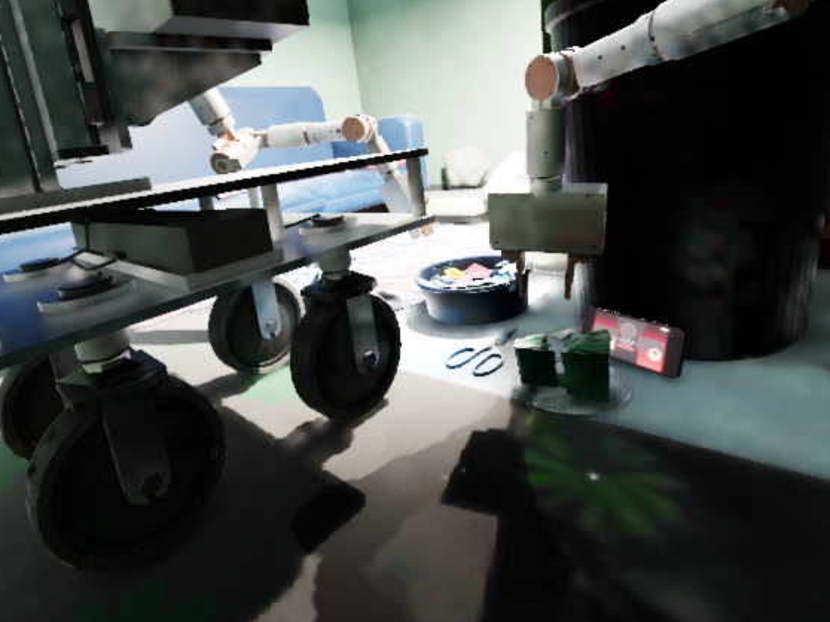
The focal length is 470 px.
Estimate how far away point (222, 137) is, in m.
1.103
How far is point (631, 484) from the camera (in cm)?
49.4
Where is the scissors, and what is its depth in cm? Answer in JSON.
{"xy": [502, 340], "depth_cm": 86.6}
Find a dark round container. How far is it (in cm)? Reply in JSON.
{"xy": [466, 305], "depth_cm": 94.2}
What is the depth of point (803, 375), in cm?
63.9
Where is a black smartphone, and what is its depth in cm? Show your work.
Location: (653, 341)
Edge pixels: (583, 329), (685, 355)
Size in the image = √((685 - 583)² + (355 - 329)²) = 105 px
Real size ≈ 15.4 cm
Depth = focal length · real size / size in the image = 470 · 15.4 / 105 = 68.9 cm
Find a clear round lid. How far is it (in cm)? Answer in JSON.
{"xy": [570, 408], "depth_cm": 63.9}
